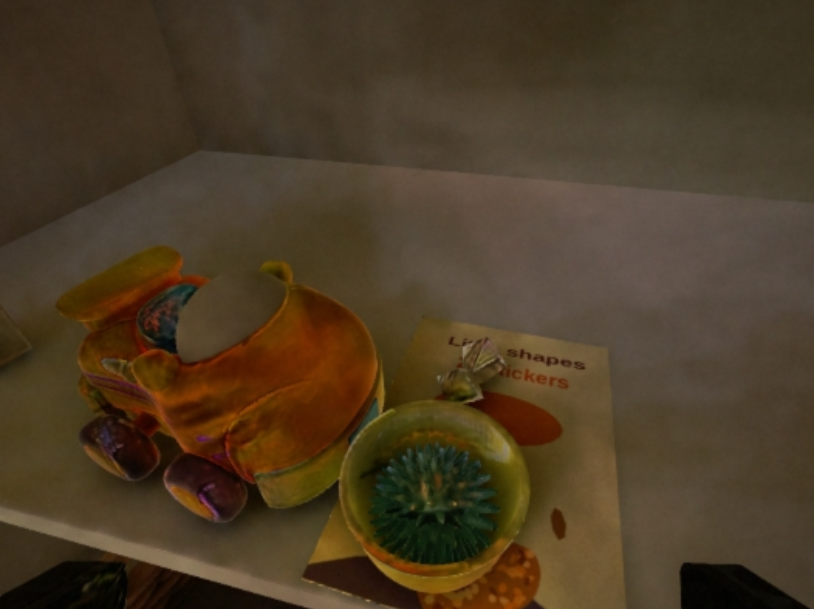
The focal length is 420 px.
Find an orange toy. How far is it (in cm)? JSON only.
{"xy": [259, 419], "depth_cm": 13.5}
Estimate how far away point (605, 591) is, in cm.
13.8
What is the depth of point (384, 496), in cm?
14.3
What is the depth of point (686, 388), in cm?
20.9
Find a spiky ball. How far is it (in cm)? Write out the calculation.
Location: (438, 510)
Edge pixels: (371, 509), (480, 500)
Span in pixels = √((480 − 371)² + (509 − 500)²) = 109 px
Actual span ≈ 3.6 cm
Depth = focal length × actual span ÷ span in pixels = 420 × 3.6 ÷ 109 = 13.9 cm
